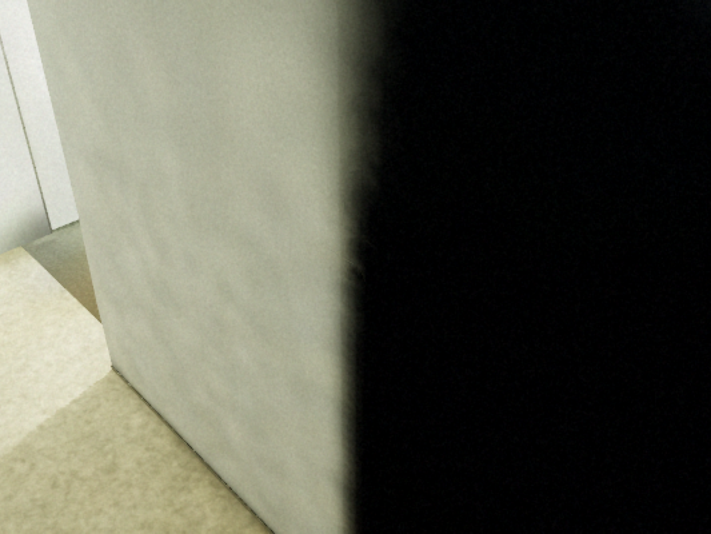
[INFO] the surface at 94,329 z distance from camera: 3.5 m
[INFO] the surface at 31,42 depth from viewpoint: 3.6 m
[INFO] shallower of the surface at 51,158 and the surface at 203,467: the surface at 203,467
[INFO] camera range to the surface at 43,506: 2.7 m
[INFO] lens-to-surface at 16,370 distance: 3.3 m
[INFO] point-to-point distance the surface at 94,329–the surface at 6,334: 0.4 m
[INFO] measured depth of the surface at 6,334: 3.5 m
